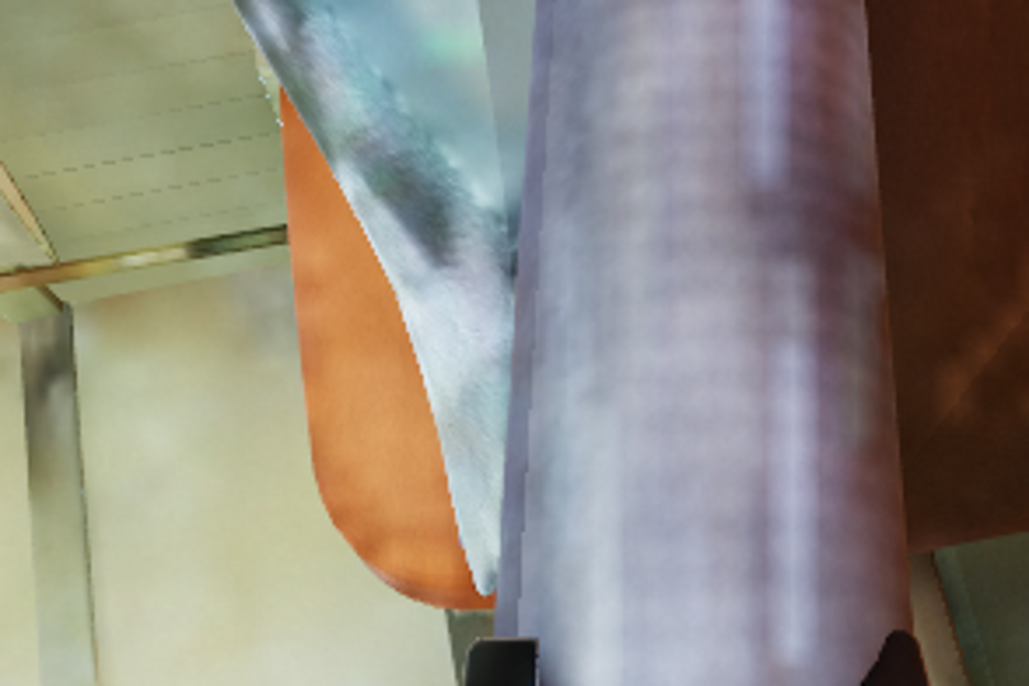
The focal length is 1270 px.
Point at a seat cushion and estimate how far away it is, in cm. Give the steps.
Position in the image: (687, 43)
Endpoints: (507, 439), (895, 419)
Size in the image = √((895 − 507)² + (439 − 419)²) = 389 px
Real size ≈ 3.9 cm
Distance = focal length × real size ÷ size in the image = 1270 × 3.9 ÷ 389 = 12.7 cm
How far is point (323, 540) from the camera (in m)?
1.708
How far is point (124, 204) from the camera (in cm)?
159.8
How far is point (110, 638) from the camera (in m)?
1.666
